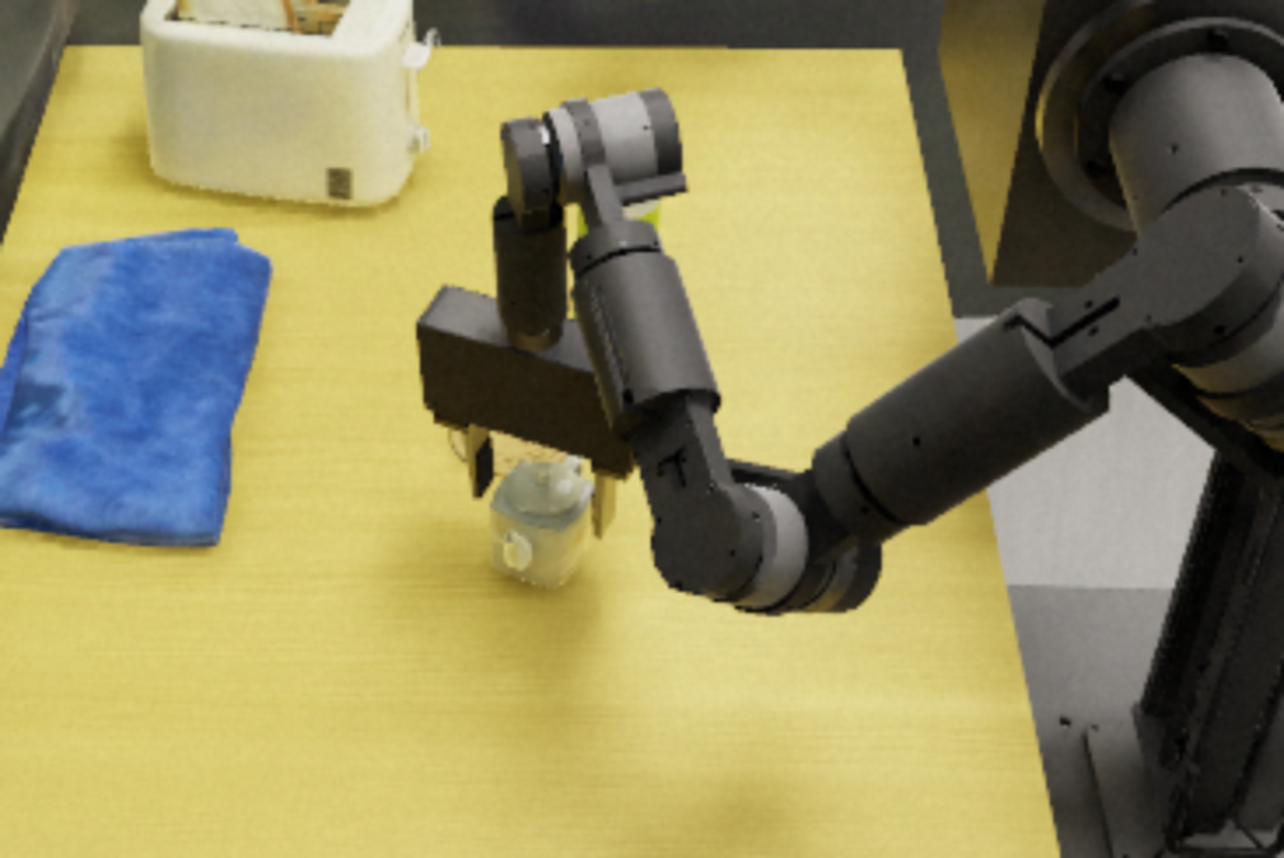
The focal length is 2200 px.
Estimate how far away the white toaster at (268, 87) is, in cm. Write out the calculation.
Physical size ≈ 23.7 cm
Opposite edges: (144, 87), (416, 87)
Size in the image = 416 − 144 = 272 px
Depth = focal length × physical size / size in the image = 2200 × 23.7 / 272 = 191.7 cm
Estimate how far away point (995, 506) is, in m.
2.710
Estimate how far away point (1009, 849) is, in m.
1.392
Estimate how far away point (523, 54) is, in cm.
212.7
